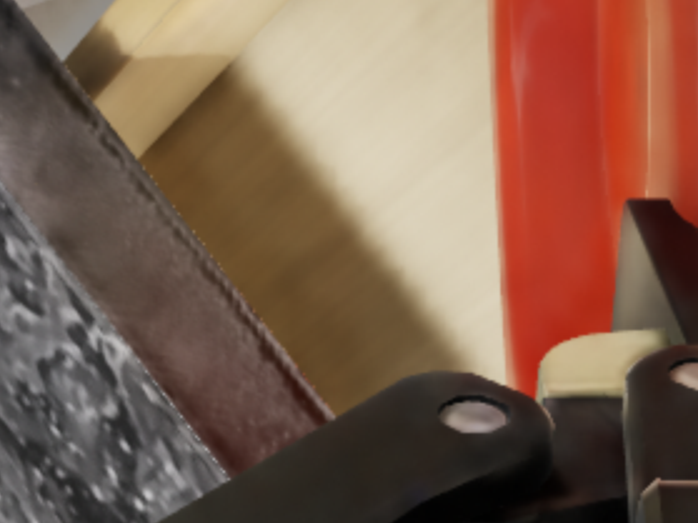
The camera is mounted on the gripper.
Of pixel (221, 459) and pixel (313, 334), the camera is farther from pixel (313, 334).
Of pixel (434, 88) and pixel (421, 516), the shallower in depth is pixel (421, 516).
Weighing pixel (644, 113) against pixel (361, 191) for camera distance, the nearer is pixel (644, 113).
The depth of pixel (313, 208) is 498 millimetres.
